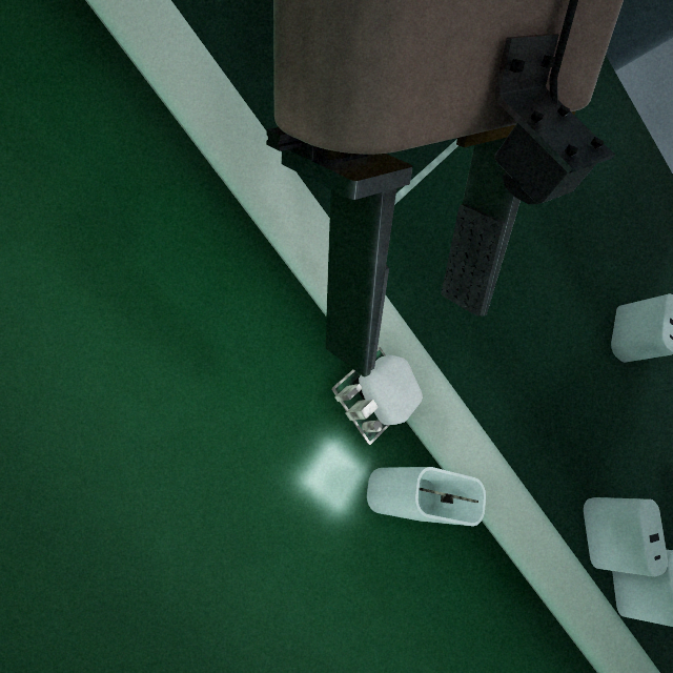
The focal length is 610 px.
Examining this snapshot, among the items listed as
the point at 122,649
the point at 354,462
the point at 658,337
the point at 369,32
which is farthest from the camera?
the point at 658,337

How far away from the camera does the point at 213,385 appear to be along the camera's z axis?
0.29 m

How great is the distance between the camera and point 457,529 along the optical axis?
0.36m

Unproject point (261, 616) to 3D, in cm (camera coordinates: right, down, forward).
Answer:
(-3.5, 13.1, 28.6)

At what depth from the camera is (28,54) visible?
0.901 ft

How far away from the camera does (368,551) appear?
324 mm

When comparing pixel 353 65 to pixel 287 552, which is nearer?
pixel 353 65

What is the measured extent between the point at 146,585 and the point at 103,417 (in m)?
0.07

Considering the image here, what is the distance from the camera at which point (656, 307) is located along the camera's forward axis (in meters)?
0.46

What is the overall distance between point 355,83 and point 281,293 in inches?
6.54

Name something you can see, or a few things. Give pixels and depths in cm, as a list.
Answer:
- white charger casing [630,543]: 39.5 cm
- circuit board [401,395]: 32.5 cm

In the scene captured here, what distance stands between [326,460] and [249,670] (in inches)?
4.03

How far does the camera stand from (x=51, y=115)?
275 millimetres

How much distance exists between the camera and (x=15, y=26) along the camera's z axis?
27.3 cm

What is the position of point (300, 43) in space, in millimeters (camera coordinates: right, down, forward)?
(-10, -81, 170)

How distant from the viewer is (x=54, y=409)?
0.832ft

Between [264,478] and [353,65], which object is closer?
[353,65]

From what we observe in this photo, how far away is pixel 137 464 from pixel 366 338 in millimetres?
116
